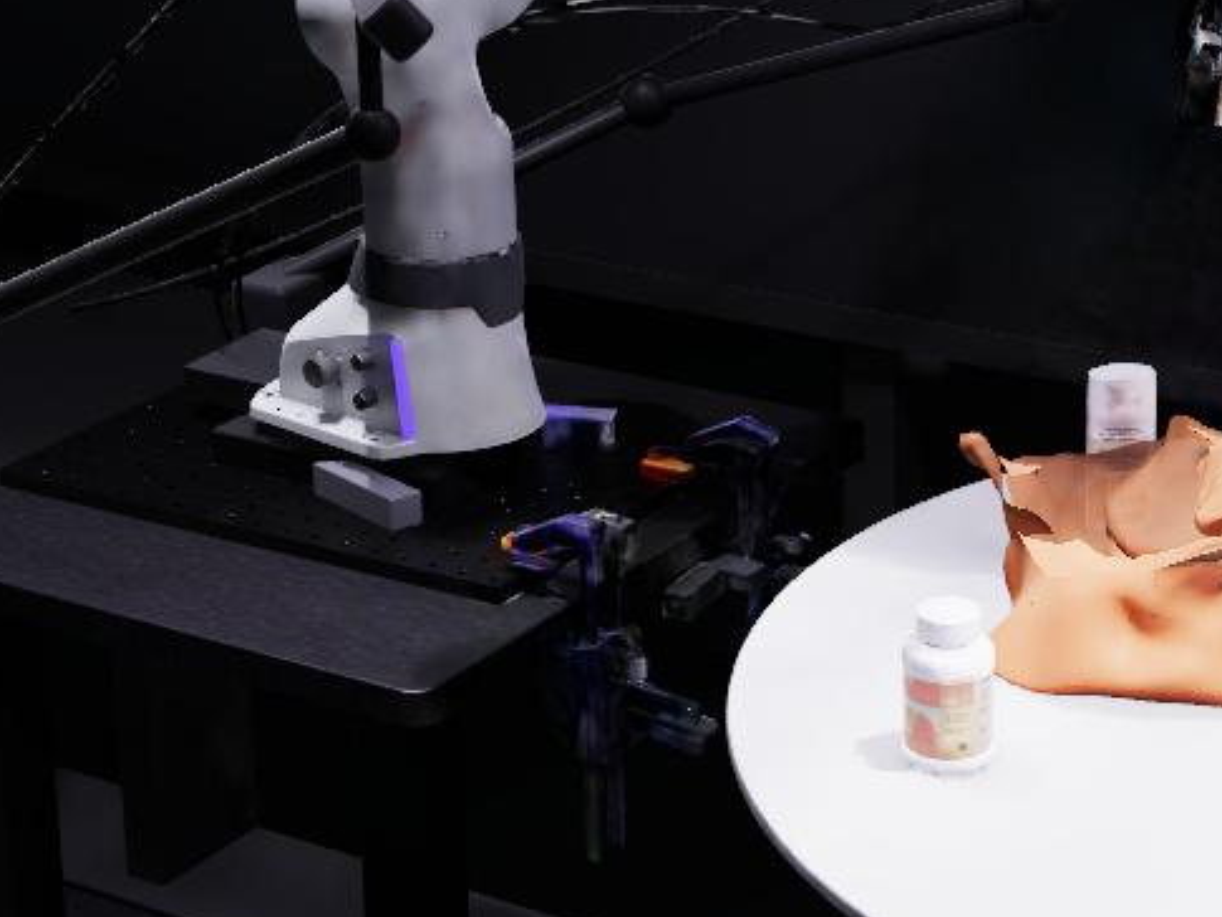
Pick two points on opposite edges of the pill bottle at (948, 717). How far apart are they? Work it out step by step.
Physical size: about 7.9 cm
Endpoints: (948, 647), (948, 772)
Apparent size = 772 - 647 = 125 px
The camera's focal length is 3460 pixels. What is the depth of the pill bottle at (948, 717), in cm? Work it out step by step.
Depth = focal length * physical size / apparent size = 3460 * 7.9 / 125 = 218.7 cm
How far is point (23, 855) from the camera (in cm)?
263.4
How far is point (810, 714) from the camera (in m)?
2.18
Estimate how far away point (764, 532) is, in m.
2.55
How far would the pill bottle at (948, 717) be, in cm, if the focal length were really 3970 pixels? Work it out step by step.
Depth = focal length * physical size / apparent size = 3970 * 7.9 / 125 = 250.9 cm
